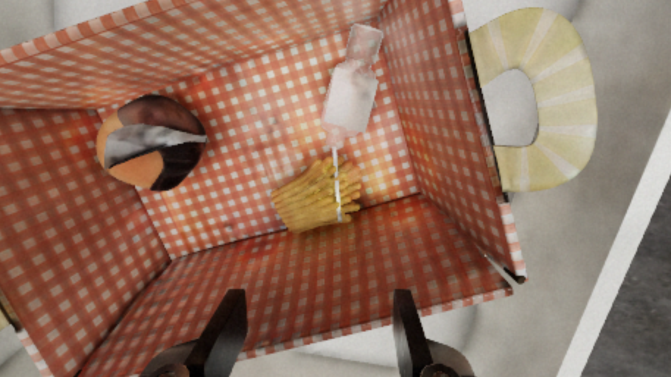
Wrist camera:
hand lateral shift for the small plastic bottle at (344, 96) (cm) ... right: 0.9
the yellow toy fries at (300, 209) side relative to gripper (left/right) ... left
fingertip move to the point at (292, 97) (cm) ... left: 2.9 / up: 8.4 / forward: 10.8
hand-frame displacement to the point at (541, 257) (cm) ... right: 14.1 / down: 2.1 / forward: 7.2
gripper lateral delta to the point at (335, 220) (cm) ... right: 0.2
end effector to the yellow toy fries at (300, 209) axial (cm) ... 9.3
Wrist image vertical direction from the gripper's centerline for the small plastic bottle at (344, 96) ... up
